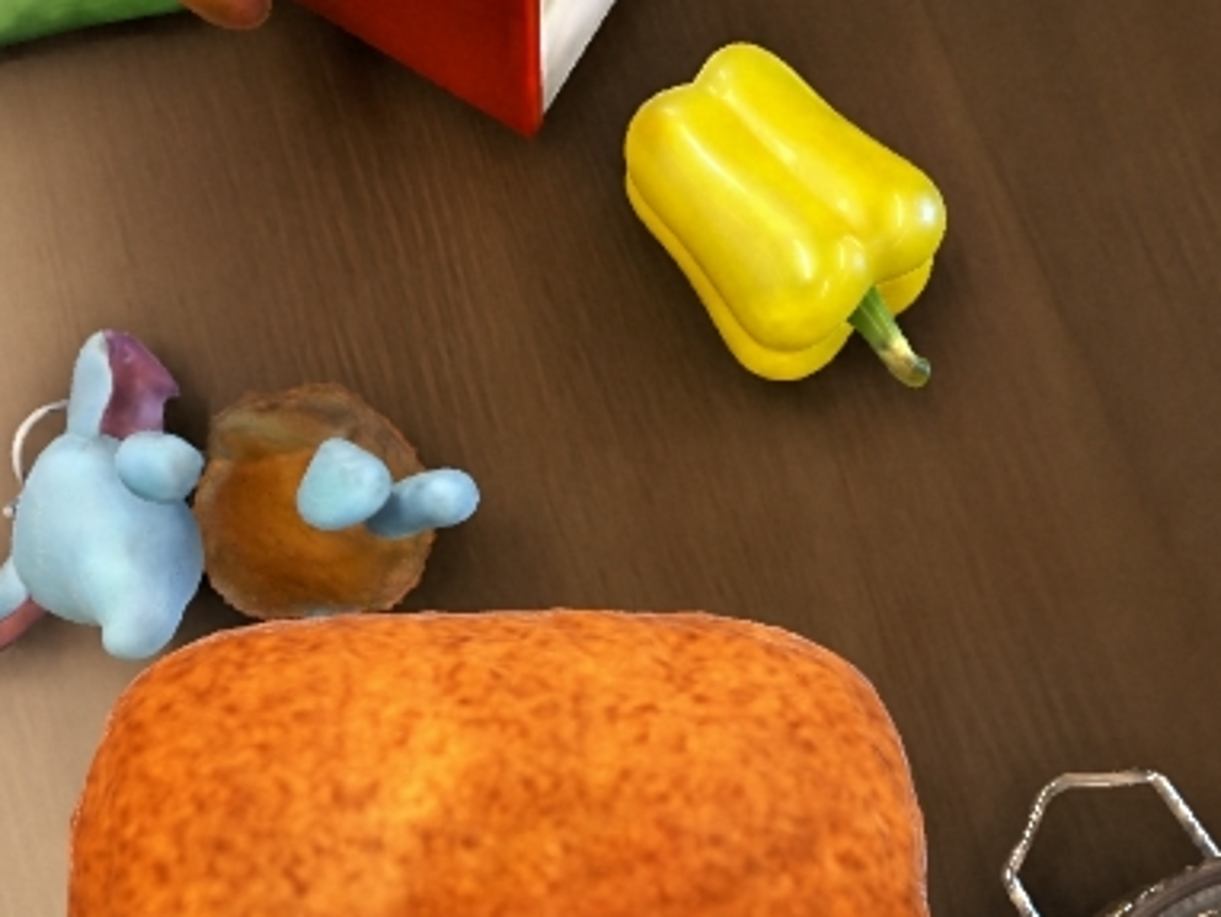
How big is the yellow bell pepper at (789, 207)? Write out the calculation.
Real size ≈ 7.2 cm
Edge pixels: (696, 78), (917, 386)
Size in pixels = sqrt((917 - 696)^2 + (386 - 78)^2) = 379 px
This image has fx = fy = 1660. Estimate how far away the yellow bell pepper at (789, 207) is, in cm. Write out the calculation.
Distance from the camera = focal length * real size / size in pixels = 1660 * 7.2 / 379 = 31.5 cm
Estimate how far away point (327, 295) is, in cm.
34.4
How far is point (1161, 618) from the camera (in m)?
0.334
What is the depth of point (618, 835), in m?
0.171
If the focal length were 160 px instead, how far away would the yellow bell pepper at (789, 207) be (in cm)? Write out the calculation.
Distance from the camera = focal length * real size / size in pixels = 160 * 7.2 / 379 = 3.0 cm
